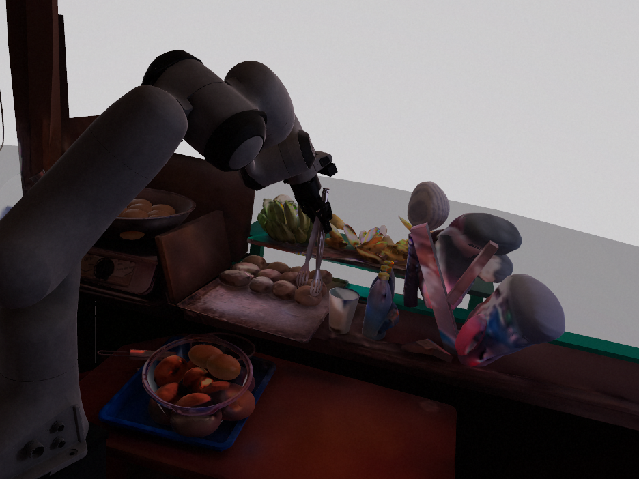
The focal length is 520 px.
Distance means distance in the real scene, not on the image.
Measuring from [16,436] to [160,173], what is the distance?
3.687 feet

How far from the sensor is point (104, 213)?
28.93 inches

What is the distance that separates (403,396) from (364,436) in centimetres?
20.1

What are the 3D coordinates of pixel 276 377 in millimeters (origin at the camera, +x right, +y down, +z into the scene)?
(-108, 345, 1293)

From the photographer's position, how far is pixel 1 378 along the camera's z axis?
0.79 metres

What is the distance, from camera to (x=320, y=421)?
3.776 feet

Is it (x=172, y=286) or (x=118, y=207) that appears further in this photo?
(x=172, y=286)

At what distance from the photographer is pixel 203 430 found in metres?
1.01

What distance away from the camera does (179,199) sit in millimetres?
1668

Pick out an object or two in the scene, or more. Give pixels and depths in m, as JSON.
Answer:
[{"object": "board", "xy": [201, 240], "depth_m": 1.507}, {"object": "tray", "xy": [214, 299], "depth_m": 1.393}]

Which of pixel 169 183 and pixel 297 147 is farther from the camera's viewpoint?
pixel 169 183

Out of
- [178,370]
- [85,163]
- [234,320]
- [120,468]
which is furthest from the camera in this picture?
[120,468]

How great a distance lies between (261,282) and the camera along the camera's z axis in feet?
4.84

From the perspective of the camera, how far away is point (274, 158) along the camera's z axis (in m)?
1.16

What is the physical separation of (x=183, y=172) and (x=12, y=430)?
1.08 m

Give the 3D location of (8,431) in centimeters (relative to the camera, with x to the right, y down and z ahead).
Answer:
(-45.1, 27.9, 75.9)

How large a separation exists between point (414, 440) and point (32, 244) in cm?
85.2

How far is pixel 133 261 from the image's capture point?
138.4 centimetres
